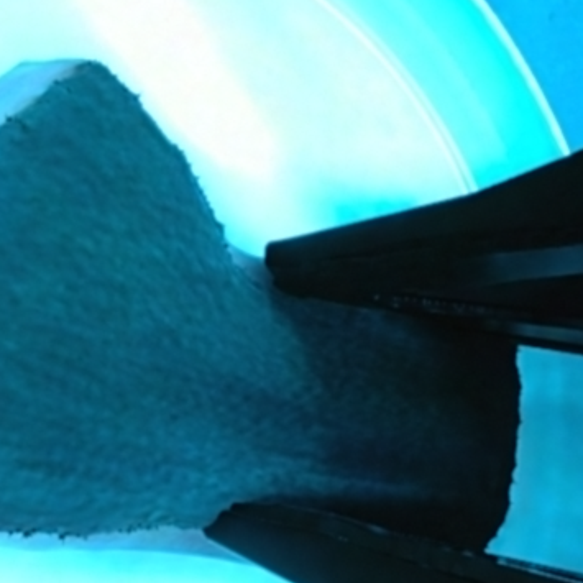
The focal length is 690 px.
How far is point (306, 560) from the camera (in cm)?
7.1
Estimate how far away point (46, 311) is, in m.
0.067
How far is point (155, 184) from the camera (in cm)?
7.7
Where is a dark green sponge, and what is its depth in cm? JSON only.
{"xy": [48, 225], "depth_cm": 6.8}
